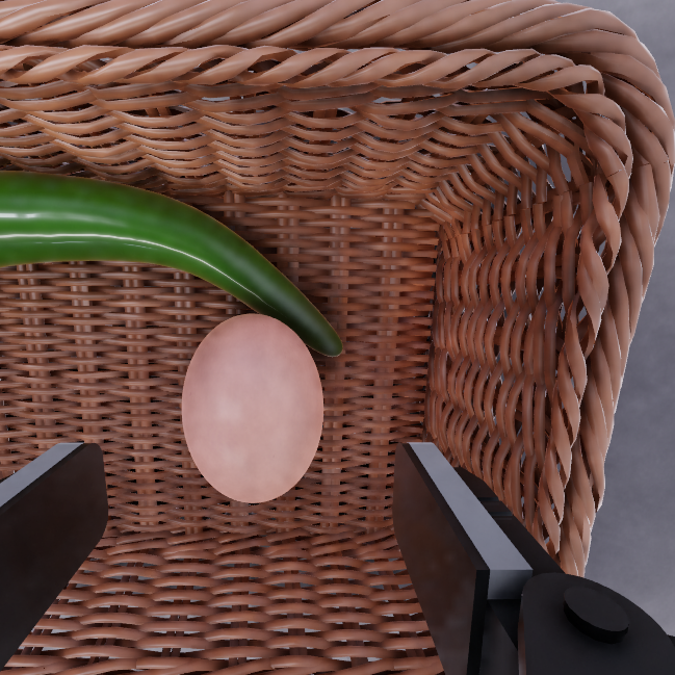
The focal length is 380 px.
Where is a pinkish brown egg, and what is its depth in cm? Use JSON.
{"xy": [281, 403], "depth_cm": 10.1}
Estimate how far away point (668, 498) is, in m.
0.167
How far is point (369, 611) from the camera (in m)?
0.136
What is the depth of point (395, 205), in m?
0.132
